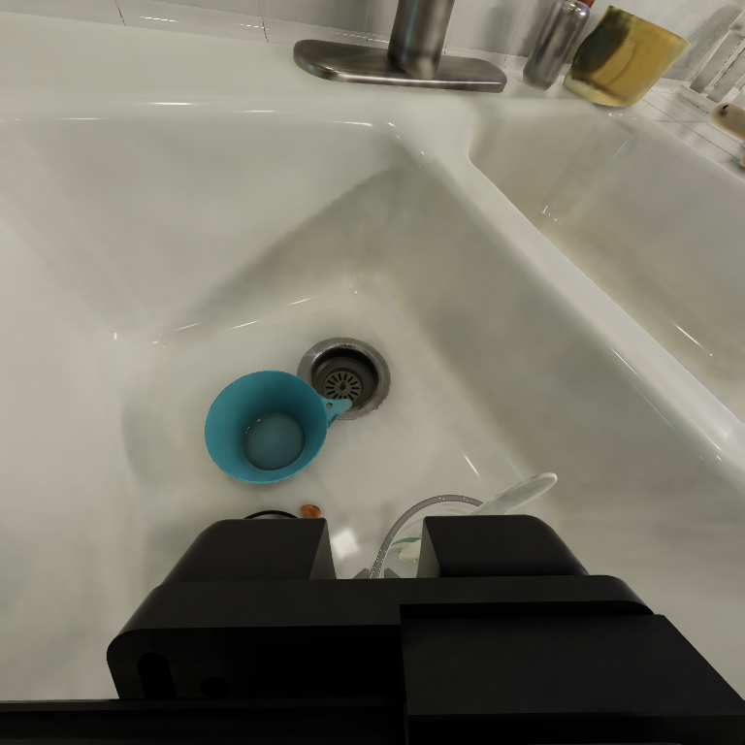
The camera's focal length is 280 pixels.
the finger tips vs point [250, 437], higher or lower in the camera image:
Lower.
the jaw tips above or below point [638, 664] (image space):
Above.
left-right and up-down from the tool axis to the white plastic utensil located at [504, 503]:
62 millimetres to the right, 34 millimetres up.
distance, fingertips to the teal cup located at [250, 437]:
194 millimetres.
